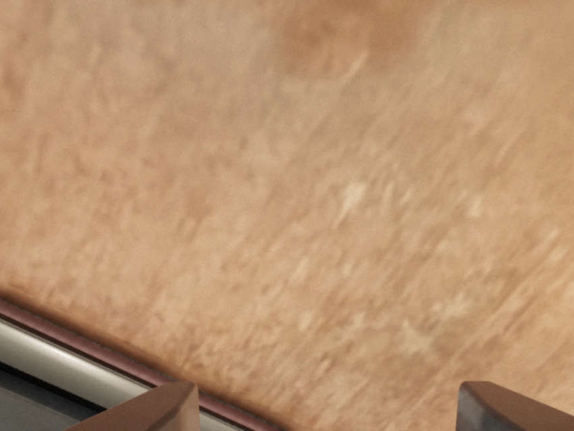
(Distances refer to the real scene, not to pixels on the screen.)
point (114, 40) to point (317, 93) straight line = 5 cm
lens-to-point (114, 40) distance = 18 cm
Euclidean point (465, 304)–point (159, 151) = 9 cm
